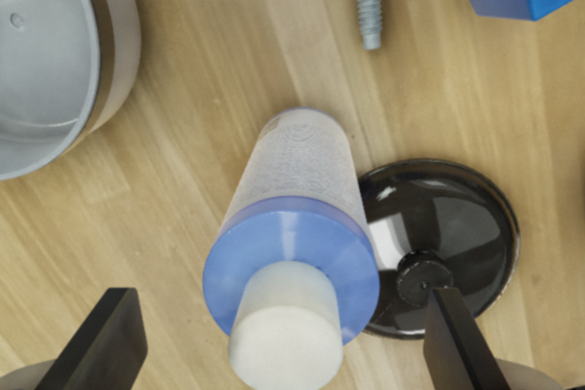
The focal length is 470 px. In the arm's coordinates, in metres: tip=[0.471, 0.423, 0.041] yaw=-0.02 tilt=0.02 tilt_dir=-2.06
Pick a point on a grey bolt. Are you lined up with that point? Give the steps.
Grey bolt: at (370, 5)
Where the gripper would land: (301, 155)
Error right in the image ≈ 0.032 m
Error up in the image ≈ 0.075 m
Image right, in the arm's axes = (cos(yaw), sin(yaw)) = (cos(-0.02), sin(-0.02)) = (1.000, -0.020)
Image up, in the arm's axes = (-sin(yaw), cos(yaw)) = (0.020, 1.000)
Move = error right × image right + error up × image up = 0.032 × (1.000, -0.020) + 0.075 × (0.020, 1.000) = (0.034, 0.074) m
New position = tip + move = (0.471, 0.423) + (0.034, 0.074) = (0.505, 0.497) m
Distance to move = √(0.034² + 0.074²) = 0.081 m
Lined up (within 0.02 m)? 0.081 ≥ 0.02, so no
